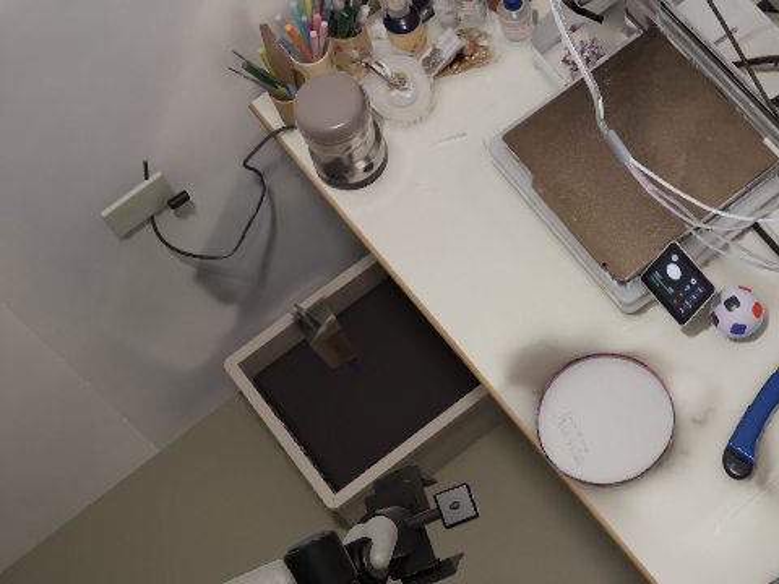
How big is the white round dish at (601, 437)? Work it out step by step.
Real size: about 17.3 cm
Edge pixels: (537, 420), (674, 420)
Size in the image = 674 - 537 = 137 px
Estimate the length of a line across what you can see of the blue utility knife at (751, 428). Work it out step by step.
Real size: about 15.8 cm
Edge pixels: (731, 478), (777, 366)
Size in the image = sqrt((777 - 731)^2 + (478 - 366)^2) = 121 px
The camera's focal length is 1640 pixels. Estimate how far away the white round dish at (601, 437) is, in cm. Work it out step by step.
Depth = focal length * real size / size in the image = 1640 * 17.3 / 137 = 207.1 cm
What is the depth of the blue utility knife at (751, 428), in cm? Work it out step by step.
Depth = focal length * real size / size in the image = 1640 * 15.8 / 121 = 214.1 cm
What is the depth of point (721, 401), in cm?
206.1
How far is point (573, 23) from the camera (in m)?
2.265
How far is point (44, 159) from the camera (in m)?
2.096
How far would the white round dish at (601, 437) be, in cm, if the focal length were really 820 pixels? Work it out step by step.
Depth = focal length * real size / size in the image = 820 * 17.3 / 137 = 103.5 cm
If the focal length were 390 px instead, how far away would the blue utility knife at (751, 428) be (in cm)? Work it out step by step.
Depth = focal length * real size / size in the image = 390 * 15.8 / 121 = 50.9 cm
